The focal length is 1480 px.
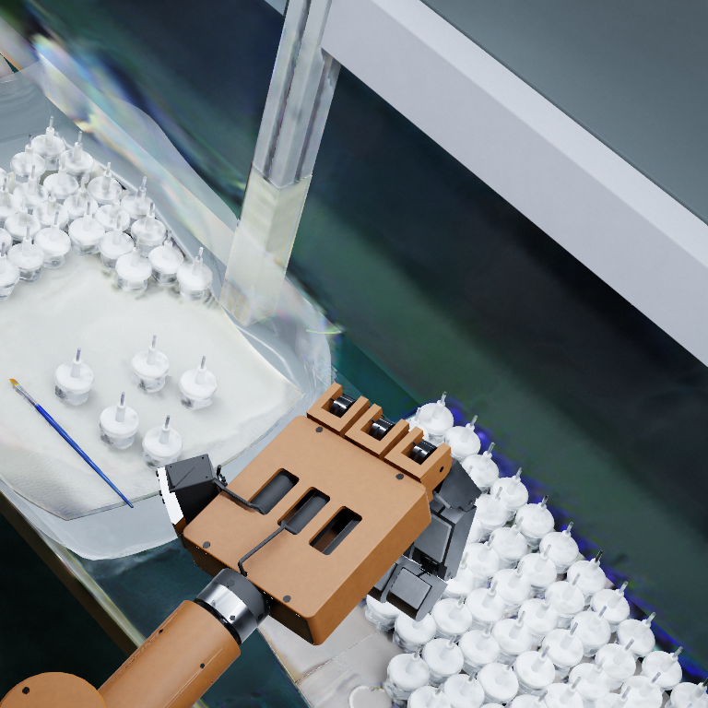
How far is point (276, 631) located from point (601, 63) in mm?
546

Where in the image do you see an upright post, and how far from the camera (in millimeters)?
[296, 123], 1312 millimeters

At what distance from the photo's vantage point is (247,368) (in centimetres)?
145.1

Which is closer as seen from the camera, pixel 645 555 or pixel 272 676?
pixel 272 676

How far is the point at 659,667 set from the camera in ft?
4.259

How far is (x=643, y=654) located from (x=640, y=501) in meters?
0.202

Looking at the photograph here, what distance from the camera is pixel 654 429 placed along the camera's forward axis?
1.538 meters

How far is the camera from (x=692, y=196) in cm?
110.8

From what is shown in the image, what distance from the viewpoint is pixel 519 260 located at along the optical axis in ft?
5.472

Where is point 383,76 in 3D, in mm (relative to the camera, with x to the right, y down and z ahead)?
(24, -227, 1212)

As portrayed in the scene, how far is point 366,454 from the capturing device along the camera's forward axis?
39.76 inches

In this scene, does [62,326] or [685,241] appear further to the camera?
[62,326]

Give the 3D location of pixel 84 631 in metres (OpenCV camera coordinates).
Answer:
(-0.374, 0.384, 2.056)

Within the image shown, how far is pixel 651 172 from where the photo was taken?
1.116 m

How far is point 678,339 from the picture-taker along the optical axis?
3.619ft

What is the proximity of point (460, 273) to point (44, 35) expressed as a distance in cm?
56.9

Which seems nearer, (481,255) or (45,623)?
(481,255)

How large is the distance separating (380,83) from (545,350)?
0.460m
